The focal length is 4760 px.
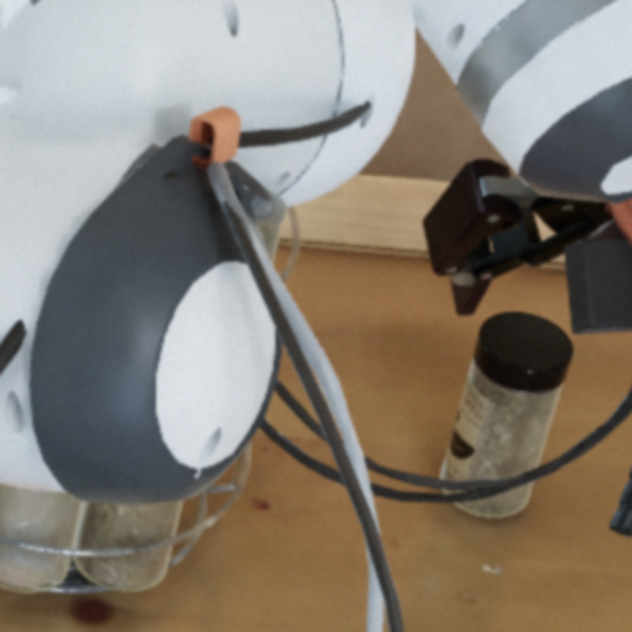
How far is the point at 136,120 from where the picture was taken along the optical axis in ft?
5.186

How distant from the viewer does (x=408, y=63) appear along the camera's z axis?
169.8 centimetres

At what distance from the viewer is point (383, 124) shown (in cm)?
169.3

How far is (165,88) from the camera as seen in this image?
1587mm

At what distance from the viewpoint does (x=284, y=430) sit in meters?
2.240

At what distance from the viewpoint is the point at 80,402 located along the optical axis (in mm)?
1512

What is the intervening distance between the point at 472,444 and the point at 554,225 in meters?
0.149

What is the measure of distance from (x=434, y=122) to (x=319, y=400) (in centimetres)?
85.6

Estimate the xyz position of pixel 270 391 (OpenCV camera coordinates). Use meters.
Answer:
(-0.015, 0.025, 1.569)

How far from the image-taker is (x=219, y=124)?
5.106 feet

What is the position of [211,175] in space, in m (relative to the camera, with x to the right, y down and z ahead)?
(-0.034, -0.046, 1.547)

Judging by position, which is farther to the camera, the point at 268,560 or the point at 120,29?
the point at 268,560

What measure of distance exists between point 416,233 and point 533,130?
1.650 ft

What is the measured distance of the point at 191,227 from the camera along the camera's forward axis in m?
1.528

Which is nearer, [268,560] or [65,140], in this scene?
[65,140]

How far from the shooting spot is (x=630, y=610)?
218.5 cm

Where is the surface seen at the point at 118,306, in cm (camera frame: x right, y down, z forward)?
(-6.3, -0.3, 150.7)

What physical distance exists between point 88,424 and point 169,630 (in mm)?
603

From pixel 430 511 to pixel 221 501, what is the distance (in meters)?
0.100

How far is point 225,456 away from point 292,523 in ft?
2.080
